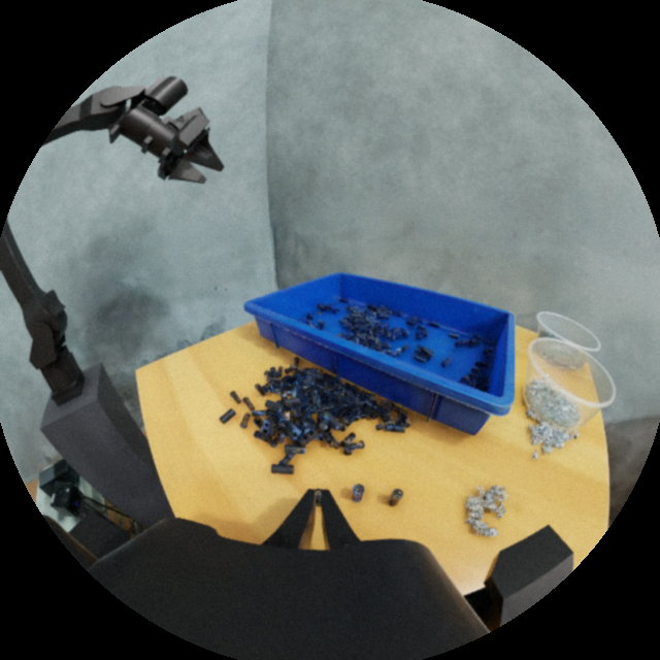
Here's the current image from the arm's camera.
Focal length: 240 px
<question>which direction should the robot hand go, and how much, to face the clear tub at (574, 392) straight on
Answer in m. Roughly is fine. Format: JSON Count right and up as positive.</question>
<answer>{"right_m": 0.35, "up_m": 0.00}</answer>
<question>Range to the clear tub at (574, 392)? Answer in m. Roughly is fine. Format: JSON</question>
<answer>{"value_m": 0.19}</answer>
